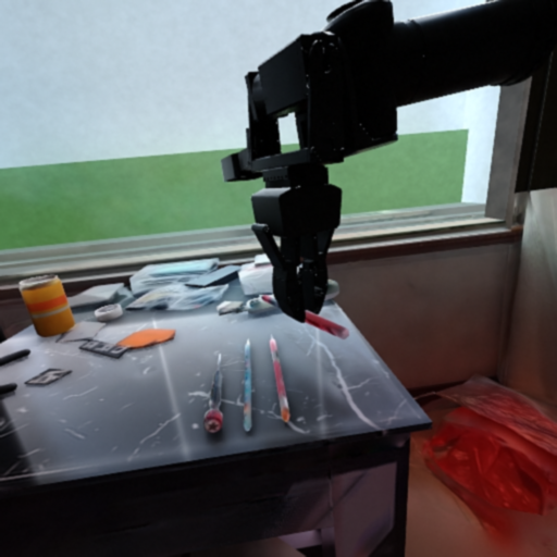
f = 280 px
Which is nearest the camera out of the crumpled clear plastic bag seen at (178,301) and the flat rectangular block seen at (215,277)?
The crumpled clear plastic bag
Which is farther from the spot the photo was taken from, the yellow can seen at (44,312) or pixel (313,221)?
The yellow can seen at (44,312)
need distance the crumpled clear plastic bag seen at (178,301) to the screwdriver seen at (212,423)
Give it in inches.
13.3 inches
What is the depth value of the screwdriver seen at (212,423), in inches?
9.4 inches
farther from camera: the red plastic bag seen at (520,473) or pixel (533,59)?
The red plastic bag seen at (520,473)
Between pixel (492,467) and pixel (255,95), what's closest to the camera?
Pixel (255,95)
